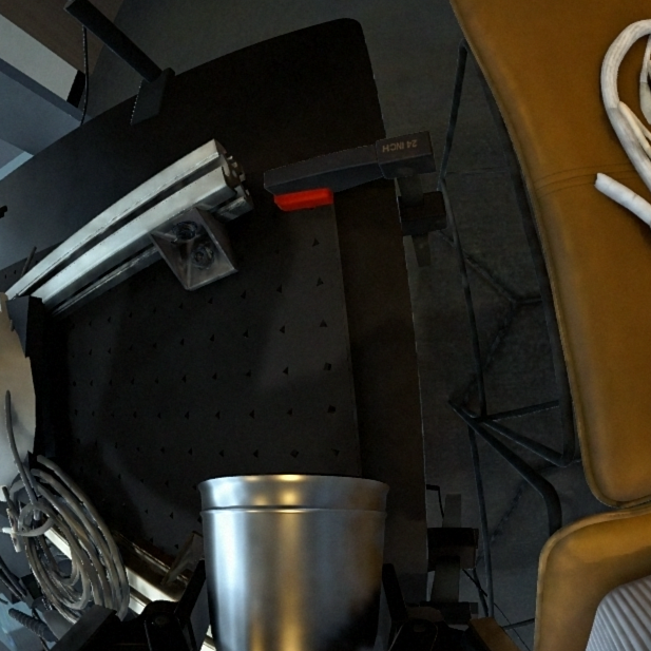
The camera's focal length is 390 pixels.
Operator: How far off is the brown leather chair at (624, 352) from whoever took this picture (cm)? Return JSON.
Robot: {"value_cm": 19.7}
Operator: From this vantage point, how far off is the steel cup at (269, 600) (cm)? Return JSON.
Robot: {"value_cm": 9.7}
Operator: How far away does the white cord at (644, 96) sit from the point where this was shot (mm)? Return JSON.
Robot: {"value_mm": 200}
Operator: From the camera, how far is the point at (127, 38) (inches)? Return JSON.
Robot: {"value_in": 10.0}
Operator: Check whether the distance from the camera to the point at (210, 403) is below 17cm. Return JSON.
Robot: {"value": false}
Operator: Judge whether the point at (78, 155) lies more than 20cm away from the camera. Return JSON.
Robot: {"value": true}
